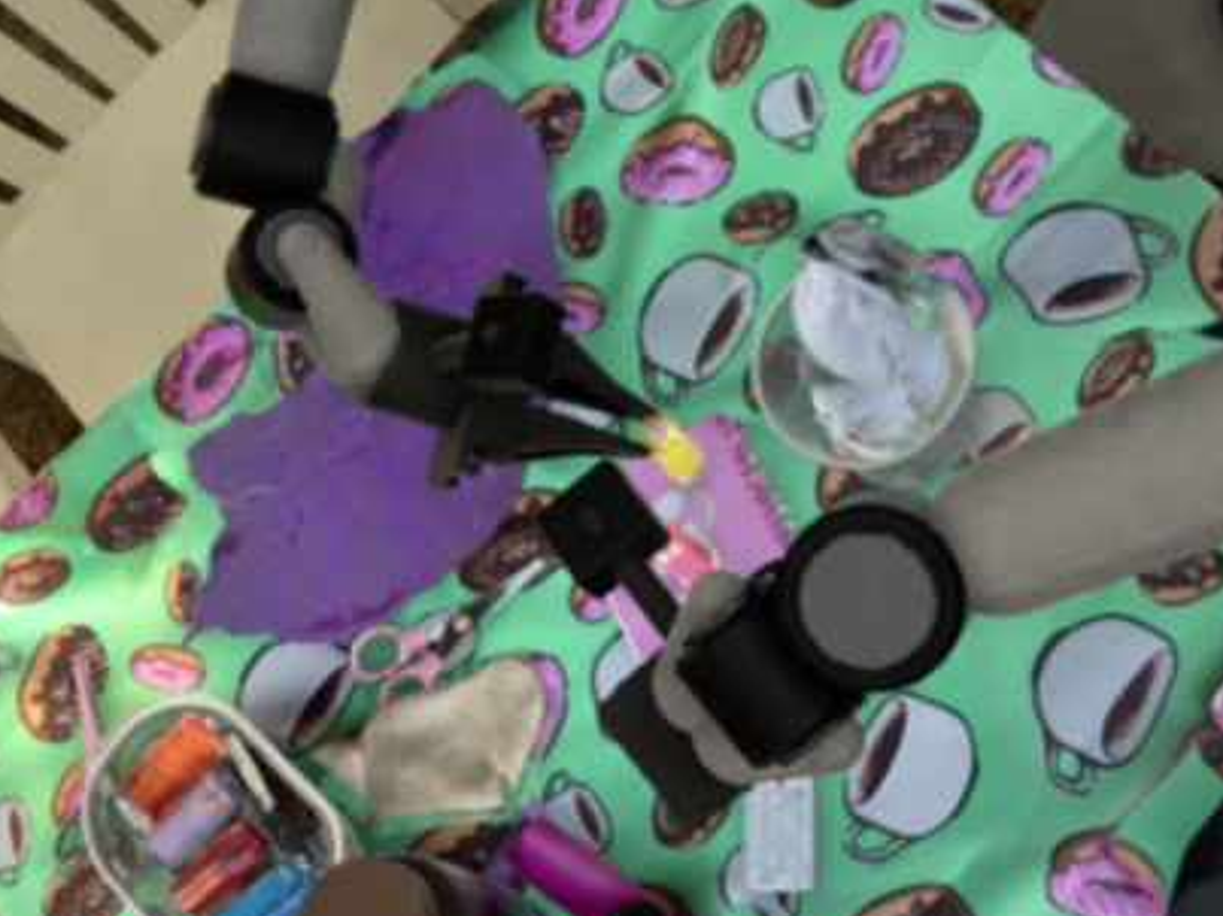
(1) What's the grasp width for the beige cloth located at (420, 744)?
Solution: ~69 mm
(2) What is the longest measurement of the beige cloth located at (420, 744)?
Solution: ~112 mm
